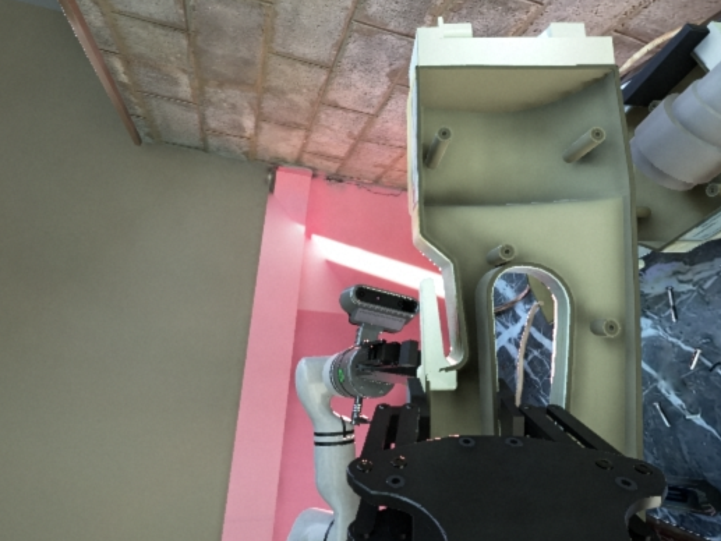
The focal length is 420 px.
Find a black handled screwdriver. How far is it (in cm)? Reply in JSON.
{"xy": [678, 499], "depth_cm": 26.6}
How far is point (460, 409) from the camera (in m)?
0.194
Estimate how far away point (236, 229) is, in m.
1.866
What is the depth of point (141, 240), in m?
1.740
